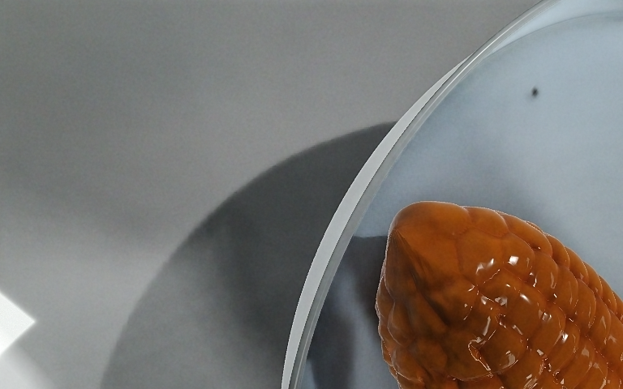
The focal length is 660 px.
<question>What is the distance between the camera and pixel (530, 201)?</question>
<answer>Its depth is about 14.3 cm.</answer>
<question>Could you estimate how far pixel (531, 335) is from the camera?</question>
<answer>Around 10.0 cm.</answer>
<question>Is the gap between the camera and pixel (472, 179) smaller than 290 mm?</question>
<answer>Yes.</answer>
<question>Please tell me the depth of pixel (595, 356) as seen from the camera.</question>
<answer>Roughly 10.5 cm.</answer>
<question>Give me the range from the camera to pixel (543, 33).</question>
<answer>It's about 13.5 cm away.</answer>
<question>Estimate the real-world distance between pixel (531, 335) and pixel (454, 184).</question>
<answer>Around 4.0 cm.</answer>
